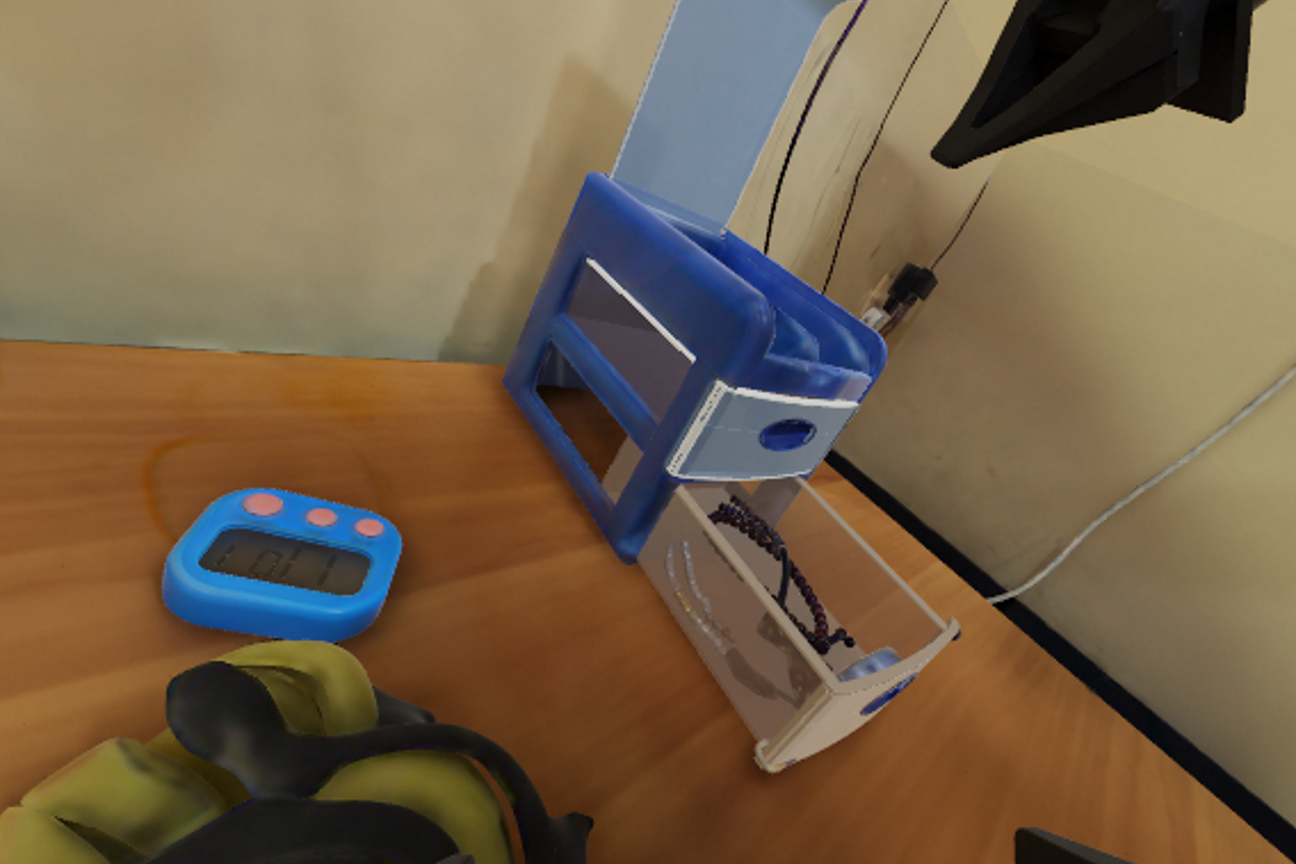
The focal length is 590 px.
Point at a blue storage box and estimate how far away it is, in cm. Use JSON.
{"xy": [713, 365], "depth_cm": 28.0}
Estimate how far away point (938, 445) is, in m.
1.03
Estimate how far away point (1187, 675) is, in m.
0.83
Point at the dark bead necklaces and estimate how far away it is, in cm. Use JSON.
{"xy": [754, 530], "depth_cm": 38.9}
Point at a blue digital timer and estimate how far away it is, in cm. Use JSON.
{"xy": [229, 561], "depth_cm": 20.3}
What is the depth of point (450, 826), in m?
0.12
